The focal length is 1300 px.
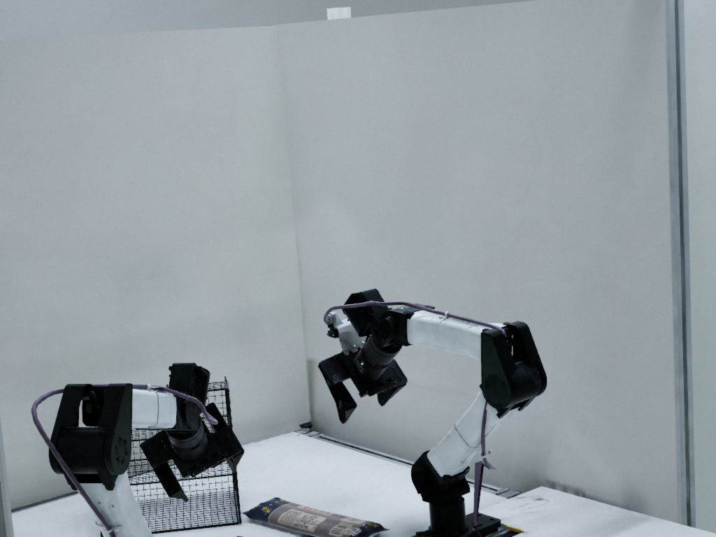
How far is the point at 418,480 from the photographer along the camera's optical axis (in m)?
2.240

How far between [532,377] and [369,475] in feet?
2.163

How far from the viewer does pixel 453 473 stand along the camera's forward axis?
2221 mm

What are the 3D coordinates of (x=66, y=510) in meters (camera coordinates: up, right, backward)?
(-0.475, -0.573, -2.558)

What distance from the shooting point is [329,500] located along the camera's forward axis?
98.85 inches

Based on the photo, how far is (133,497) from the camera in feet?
5.955

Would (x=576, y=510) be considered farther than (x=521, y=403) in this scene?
Yes

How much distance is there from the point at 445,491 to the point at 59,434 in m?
0.780

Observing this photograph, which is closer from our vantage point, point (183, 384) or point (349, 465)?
point (183, 384)

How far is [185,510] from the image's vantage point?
2.514 meters

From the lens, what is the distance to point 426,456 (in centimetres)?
223.6

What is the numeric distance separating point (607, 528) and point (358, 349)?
1.790 feet

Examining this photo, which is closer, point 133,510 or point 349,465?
point 133,510

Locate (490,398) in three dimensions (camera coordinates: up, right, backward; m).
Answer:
(-0.208, 0.213, -2.088)

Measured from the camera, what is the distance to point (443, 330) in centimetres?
216.7

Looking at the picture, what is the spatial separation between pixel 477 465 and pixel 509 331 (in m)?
0.326

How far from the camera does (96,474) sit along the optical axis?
1.756 meters
